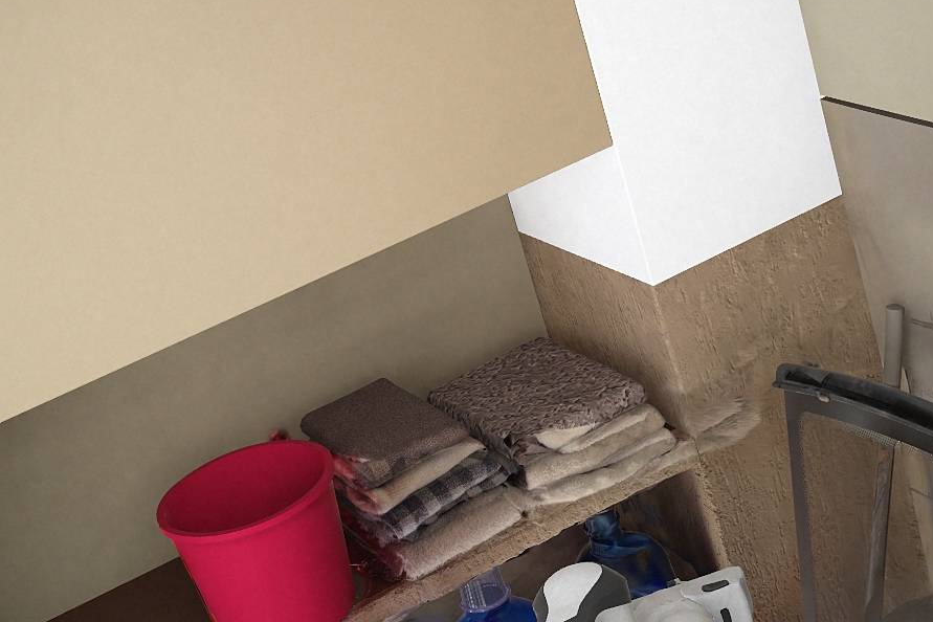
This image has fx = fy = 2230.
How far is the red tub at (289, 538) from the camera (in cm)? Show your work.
Real size ≈ 18.6 cm
Edge pixels: (178, 552), (342, 525)
Size in pixels = √((342 - 178)² + (552 - 525)²) = 166 px
Depth = focal length · real size / size in pixels = 2230 · 18.6 / 166 = 249.9 cm
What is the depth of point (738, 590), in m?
2.409
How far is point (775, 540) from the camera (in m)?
2.828
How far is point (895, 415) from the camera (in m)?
2.461
